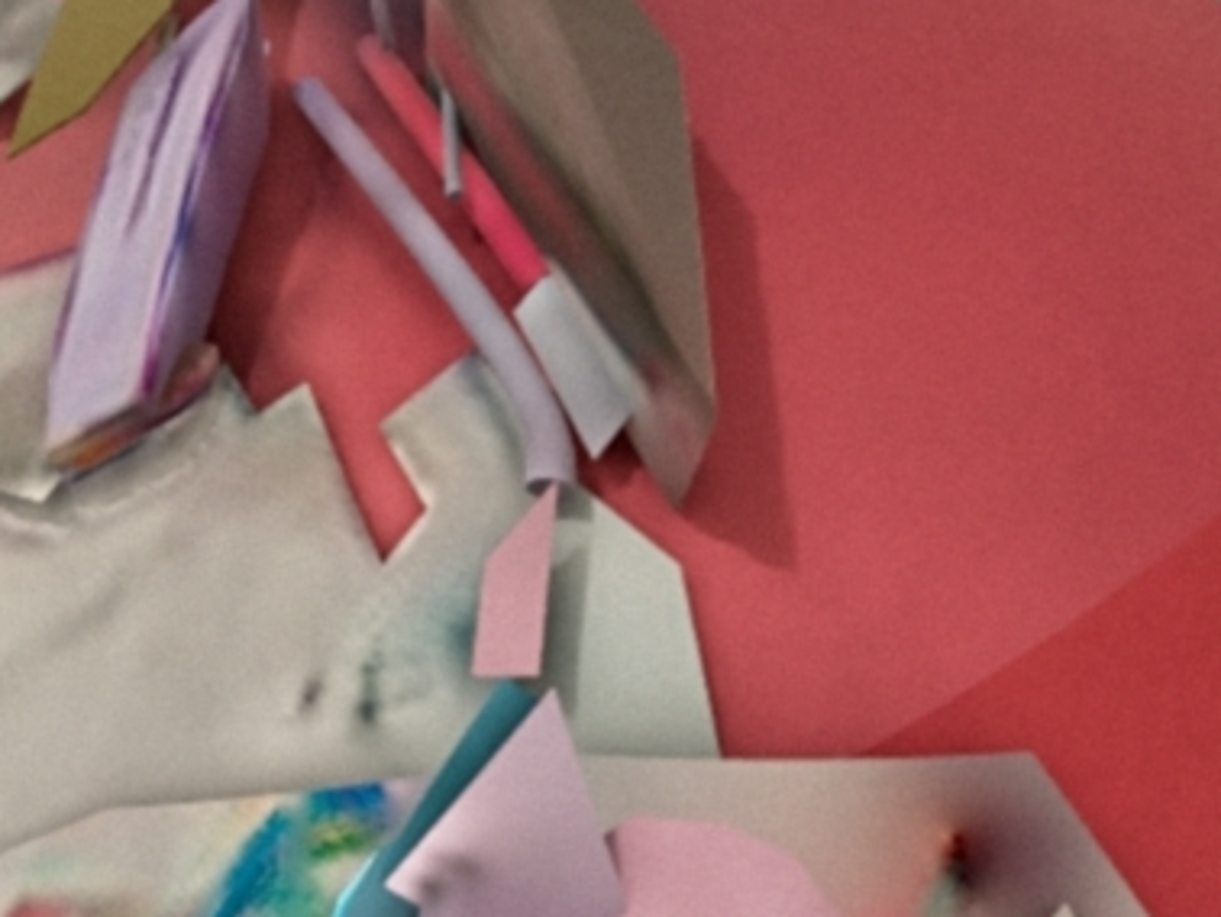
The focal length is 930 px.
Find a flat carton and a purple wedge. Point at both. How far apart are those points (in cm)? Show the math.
Flat carton: pixel (550, 82), depth ≈ 29.0 cm
Purple wedge: pixel (172, 172), depth ≈ 27.5 cm
Offset in the image plane ≈ 12.6 cm
Depth offset = 29.0 - 27.5 = 1.5 cm
Total distance = √(offset in the image plane² + depth offset²) = √(12.6² + 1.5²) = 12.7 cm
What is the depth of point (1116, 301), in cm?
35.0
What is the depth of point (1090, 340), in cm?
33.6
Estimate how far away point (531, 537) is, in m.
0.24
